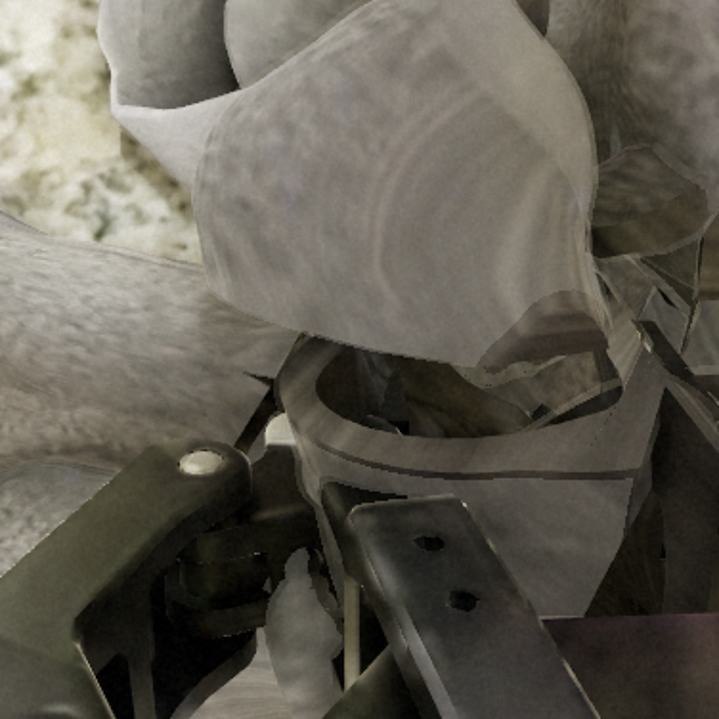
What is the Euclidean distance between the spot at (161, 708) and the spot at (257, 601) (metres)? ~0.016 m.
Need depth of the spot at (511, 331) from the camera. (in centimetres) ~10.5 cm.
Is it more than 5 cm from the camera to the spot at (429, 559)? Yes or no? Yes.
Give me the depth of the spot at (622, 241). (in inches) ~4.9 in.
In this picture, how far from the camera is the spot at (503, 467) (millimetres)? ~111 mm.
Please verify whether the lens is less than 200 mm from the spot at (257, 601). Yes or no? Yes.
